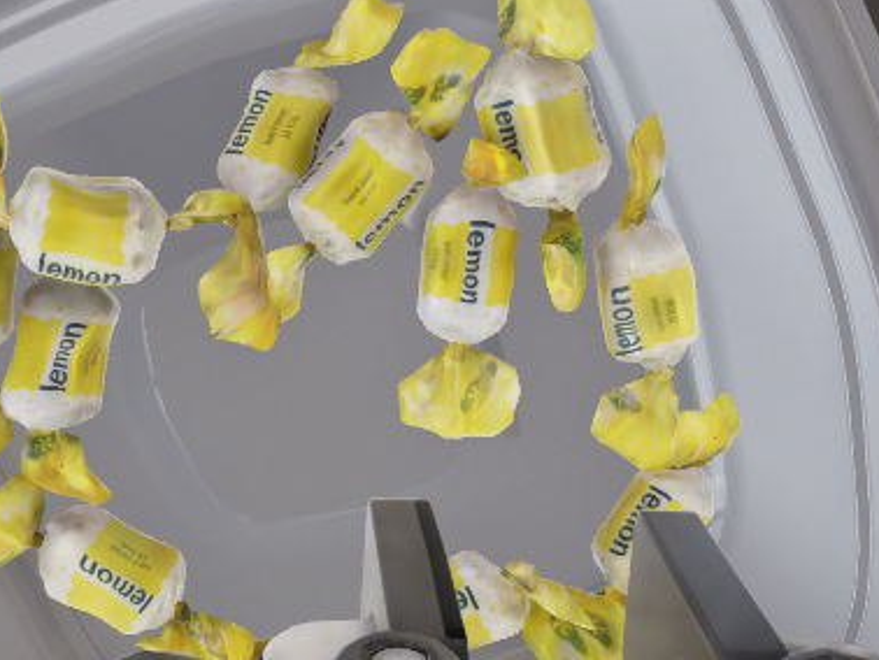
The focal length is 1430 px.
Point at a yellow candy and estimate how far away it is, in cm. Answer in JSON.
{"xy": [538, 105], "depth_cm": 21.9}
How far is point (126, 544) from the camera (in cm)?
24.7
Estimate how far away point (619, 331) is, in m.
0.234
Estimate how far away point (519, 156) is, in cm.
22.6
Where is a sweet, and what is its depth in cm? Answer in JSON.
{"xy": [477, 270], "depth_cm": 23.2}
